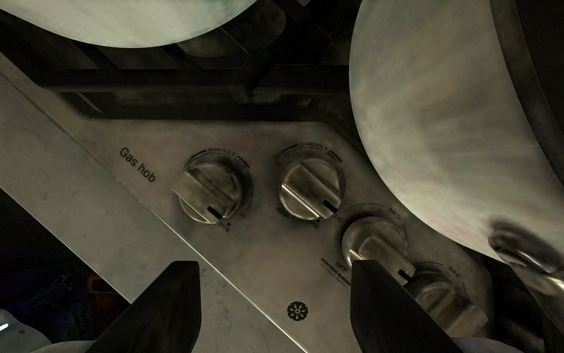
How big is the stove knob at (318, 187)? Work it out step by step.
Actual size: about 4.2 cm
Edge pixels: (278, 189), (341, 187)
Size in pixels = sqrt((341 - 278)^2 + (189 - 187)^2) = 63 px
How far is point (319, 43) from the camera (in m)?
0.155
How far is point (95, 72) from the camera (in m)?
0.149
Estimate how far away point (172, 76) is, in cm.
15.0
